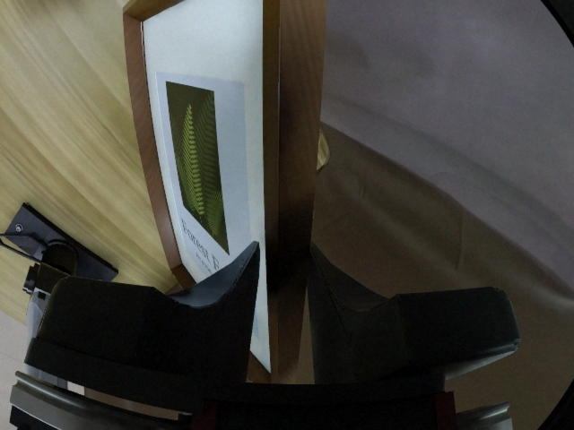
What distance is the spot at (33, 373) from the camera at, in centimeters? Around 17.8 cm.
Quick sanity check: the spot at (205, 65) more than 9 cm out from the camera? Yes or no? Yes.
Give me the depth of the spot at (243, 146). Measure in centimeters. About 13.8 cm from the camera.
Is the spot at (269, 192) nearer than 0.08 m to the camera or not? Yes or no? No.
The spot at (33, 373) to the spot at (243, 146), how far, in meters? Approximately 0.295 m.
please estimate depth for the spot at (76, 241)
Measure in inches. Estimated at 15.8 in.
